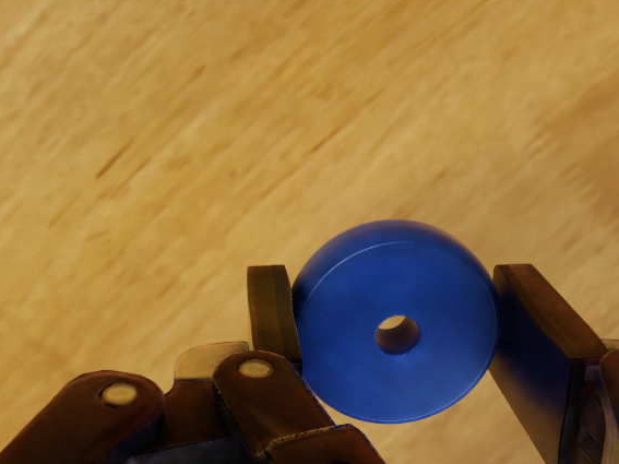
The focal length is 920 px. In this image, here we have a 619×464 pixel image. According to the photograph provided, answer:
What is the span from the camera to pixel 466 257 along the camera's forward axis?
161 mm

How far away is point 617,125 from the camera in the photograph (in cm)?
24.1

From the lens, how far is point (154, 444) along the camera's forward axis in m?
0.117

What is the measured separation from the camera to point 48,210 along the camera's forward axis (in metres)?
0.230

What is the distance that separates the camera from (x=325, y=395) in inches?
6.57

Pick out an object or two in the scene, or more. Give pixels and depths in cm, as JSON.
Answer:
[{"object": "blue ring", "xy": [411, 360], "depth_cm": 16.6}]

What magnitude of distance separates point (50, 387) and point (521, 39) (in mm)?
154

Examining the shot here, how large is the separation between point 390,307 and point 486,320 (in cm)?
1.7

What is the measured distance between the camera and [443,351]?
0.166 m

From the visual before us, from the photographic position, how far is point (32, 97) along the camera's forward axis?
21.9 centimetres

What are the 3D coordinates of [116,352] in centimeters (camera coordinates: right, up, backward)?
(-5.3, -3.3, -24.7)

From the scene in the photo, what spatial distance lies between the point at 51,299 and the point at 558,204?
0.447 ft

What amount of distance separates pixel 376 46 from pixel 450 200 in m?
0.046

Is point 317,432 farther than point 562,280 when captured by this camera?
No

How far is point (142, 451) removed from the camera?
0.116 metres

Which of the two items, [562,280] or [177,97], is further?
[562,280]

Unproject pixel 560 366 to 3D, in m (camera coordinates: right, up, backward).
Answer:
(0.037, -0.020, -0.142)
